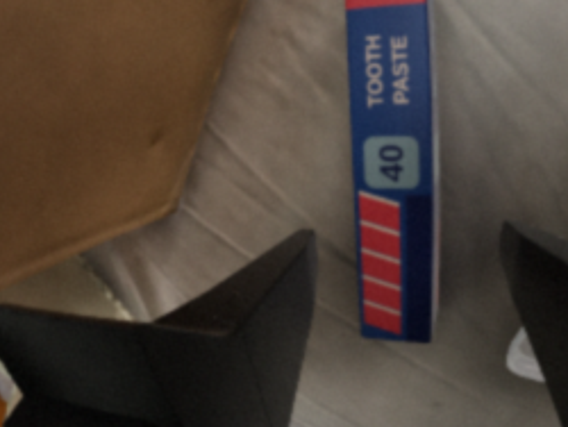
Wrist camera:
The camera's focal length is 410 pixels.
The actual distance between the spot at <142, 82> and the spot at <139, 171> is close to 3.5 cm.
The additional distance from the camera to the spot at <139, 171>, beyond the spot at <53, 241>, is 2.5 cm.
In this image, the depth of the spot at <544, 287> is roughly 7.3 cm.
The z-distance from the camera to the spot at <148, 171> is 15.0 cm.
